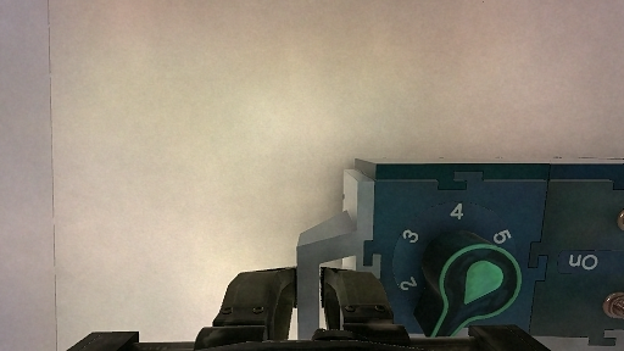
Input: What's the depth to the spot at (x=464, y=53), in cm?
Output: 20.4 cm or so.
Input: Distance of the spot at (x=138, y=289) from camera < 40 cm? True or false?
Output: true
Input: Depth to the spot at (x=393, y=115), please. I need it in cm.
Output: Maybe 21.6 cm.
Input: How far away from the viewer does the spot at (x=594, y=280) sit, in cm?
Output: Somewhere near 13.4 cm.
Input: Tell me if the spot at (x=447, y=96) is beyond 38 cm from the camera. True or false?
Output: false
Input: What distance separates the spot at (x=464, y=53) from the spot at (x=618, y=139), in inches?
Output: I get 6.4 in.
